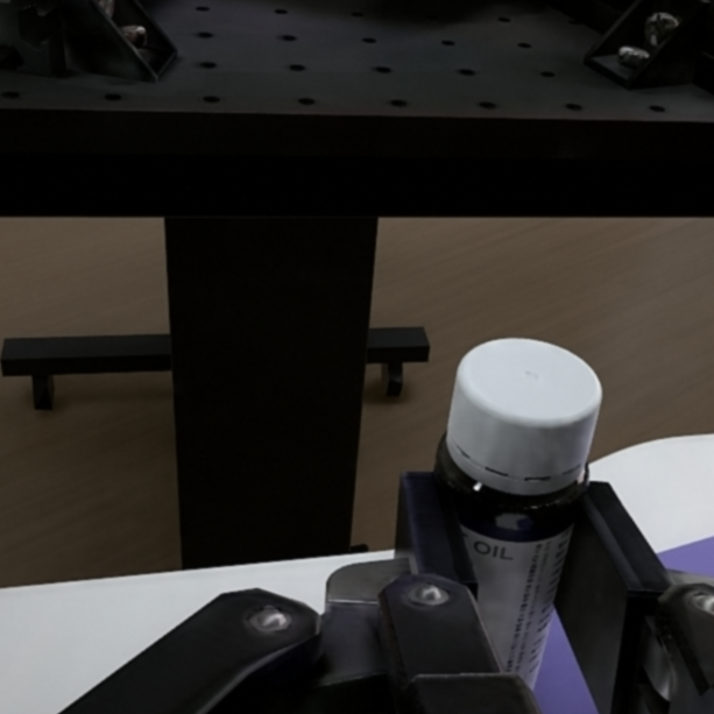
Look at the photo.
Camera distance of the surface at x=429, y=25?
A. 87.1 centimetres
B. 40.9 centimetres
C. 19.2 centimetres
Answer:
B
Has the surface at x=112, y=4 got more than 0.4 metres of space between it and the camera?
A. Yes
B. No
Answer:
B
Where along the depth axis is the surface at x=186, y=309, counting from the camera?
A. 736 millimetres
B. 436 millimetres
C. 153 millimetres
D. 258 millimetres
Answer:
B
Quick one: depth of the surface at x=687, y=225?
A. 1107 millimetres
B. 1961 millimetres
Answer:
B
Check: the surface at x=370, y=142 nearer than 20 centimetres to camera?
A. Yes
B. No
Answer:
B
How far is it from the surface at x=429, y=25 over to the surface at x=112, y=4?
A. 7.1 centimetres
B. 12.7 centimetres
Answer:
B
